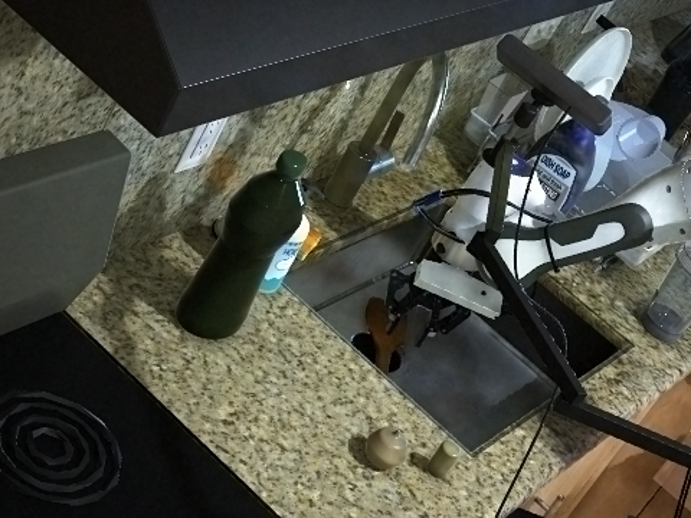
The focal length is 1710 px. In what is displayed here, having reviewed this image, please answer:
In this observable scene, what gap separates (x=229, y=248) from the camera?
222.1cm

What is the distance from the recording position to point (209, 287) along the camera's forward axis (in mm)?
2253

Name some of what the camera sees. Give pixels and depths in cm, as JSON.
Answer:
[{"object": "faucet spout", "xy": [400, 79], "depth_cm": 257.5}, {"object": "tap", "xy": [343, 184], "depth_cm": 267.2}, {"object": "clear container", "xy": [687, 285], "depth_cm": 277.1}, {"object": "black cylindrical container", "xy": [690, 74], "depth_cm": 323.8}]

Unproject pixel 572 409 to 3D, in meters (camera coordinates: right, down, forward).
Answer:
(0.246, 0.163, 1.858)

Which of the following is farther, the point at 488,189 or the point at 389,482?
the point at 488,189

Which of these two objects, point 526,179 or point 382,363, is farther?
point 382,363

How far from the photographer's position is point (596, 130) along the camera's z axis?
6.984ft

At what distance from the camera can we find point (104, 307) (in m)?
2.253

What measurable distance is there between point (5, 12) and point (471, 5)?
0.611 meters

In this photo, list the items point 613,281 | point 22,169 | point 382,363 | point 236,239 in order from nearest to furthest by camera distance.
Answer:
1. point 22,169
2. point 236,239
3. point 382,363
4. point 613,281

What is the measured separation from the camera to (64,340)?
2.147 m

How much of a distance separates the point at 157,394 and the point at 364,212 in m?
0.674

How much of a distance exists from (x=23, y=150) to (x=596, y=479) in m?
1.542

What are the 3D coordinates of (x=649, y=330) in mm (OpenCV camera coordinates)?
(503, 118, 2837)

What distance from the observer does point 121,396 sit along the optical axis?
211.5 cm

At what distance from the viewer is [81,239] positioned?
6.783 ft

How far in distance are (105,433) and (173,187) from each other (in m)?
0.434

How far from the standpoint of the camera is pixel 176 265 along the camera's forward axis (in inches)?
94.32
